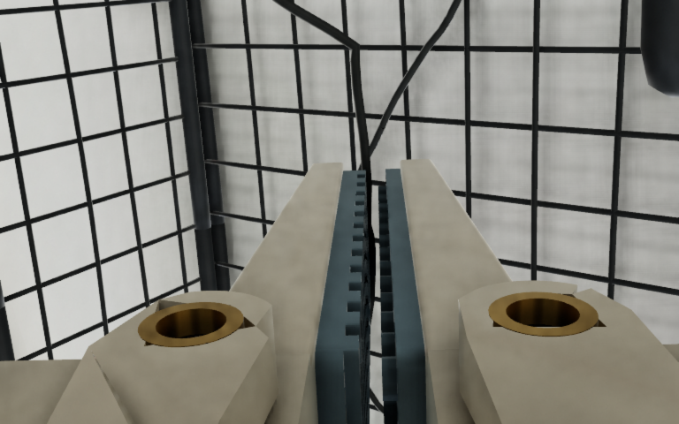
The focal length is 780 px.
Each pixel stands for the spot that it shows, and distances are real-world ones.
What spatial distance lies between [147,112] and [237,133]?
3.0cm

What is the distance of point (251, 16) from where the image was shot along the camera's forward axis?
6.50 inches

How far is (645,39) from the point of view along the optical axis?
66 mm

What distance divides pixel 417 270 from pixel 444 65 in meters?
0.08

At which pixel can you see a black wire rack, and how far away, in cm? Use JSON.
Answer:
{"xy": [194, 49], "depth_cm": 17.1}

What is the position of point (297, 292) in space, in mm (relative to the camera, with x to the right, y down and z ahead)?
(-3, 6, 62)

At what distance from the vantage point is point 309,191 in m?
0.09

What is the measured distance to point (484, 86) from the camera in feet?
0.45

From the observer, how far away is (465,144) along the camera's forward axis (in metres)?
0.14

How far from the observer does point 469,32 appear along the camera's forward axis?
13.2cm

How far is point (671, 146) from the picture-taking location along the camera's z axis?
0.402 ft

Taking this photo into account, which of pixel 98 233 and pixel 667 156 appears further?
pixel 98 233

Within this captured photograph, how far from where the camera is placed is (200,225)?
0.18 m

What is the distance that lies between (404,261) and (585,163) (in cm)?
7.2

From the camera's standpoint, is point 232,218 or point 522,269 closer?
point 522,269

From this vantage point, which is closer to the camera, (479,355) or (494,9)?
(479,355)

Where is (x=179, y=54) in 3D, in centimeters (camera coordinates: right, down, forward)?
(-3.4, -3.4, 16.8)

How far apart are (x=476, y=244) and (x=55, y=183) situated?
17.9 centimetres
